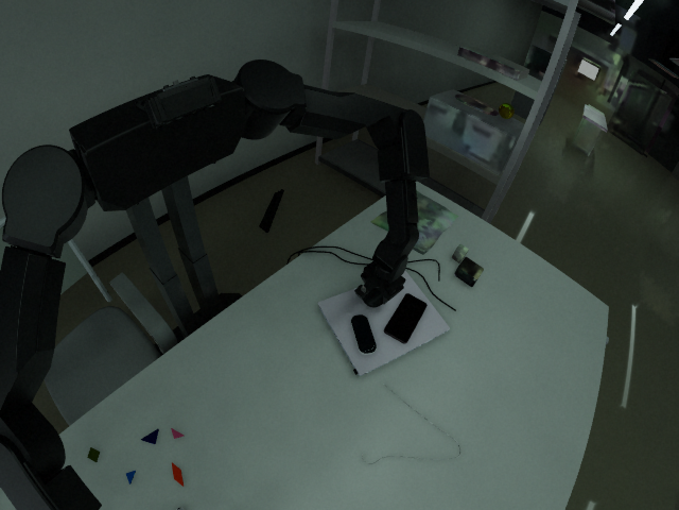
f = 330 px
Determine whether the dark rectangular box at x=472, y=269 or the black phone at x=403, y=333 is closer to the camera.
The black phone is in front.
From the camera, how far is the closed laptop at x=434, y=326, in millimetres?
Depth: 903 millimetres.
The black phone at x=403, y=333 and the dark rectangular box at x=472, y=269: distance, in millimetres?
Close to 359 millimetres.
